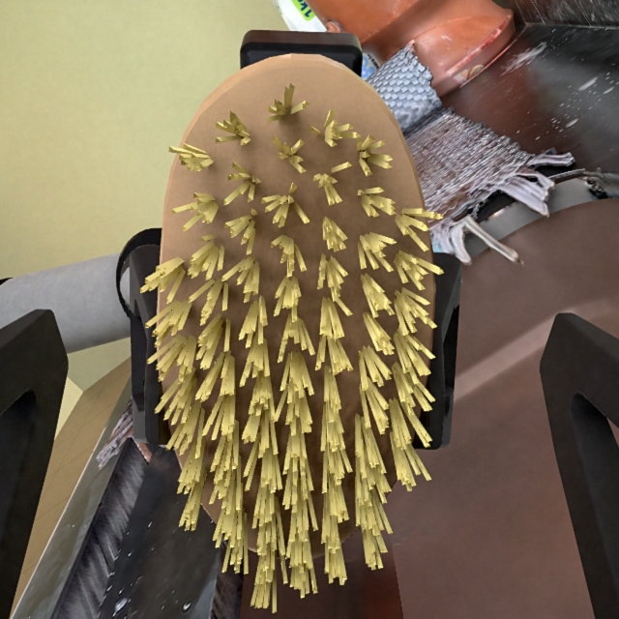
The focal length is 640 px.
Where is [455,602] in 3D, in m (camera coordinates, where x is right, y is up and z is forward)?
(0.089, -0.179, 0.394)

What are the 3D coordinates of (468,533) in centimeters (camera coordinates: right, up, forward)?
(10.6, -14.9, 42.8)

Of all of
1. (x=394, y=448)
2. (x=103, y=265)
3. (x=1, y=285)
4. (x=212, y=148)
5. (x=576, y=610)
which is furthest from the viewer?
(x=1, y=285)

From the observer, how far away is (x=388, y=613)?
1.351 feet

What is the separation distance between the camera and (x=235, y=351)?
147 millimetres

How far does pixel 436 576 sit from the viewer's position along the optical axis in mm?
416

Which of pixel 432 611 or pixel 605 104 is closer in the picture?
pixel 432 611

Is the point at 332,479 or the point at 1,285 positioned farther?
the point at 1,285

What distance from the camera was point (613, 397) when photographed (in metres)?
0.095

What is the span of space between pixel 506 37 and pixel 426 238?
2.510ft

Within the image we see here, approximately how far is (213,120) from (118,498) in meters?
0.391

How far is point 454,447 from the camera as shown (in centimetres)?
49.6

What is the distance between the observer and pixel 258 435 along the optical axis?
0.156 metres

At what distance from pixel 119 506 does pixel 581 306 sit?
363mm

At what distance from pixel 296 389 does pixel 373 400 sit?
21mm

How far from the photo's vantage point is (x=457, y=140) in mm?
612

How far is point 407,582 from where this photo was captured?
1.395ft
